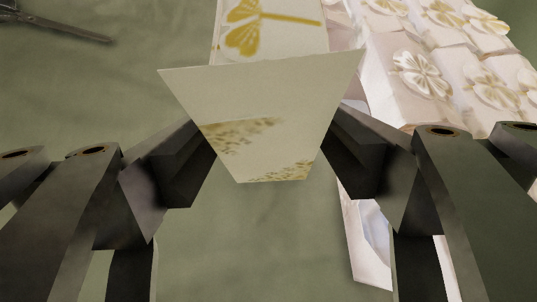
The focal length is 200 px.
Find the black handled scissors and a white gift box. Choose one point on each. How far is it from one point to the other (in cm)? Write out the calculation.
Black handled scissors: at (11, 5), depth: about 19.6 cm
White gift box: at (284, 112), depth: about 6.8 cm
Offset across the image: about 29.4 cm
Depth offset = 19.6 - 6.8 = 12.8 cm
Total distance = sqrt(offset across the image^2 + depth offset^2) = sqrt(29.4^2 + 12.8^2) = 32.1 cm
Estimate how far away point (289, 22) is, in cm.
8.2
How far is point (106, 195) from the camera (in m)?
0.033
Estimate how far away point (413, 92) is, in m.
0.137
